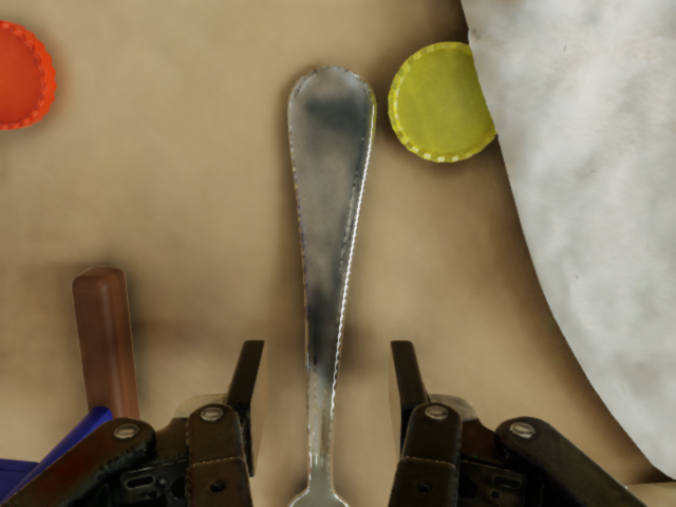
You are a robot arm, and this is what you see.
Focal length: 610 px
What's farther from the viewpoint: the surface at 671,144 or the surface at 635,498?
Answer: surface at 671,144
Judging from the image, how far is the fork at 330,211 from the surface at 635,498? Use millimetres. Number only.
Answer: 104
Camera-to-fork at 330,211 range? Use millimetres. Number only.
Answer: 179
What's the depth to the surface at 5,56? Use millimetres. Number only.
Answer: 180
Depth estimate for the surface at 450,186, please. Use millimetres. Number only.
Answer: 177
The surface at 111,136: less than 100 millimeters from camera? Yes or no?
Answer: No
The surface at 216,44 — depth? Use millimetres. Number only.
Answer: 175
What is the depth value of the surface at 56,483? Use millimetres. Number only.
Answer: 120
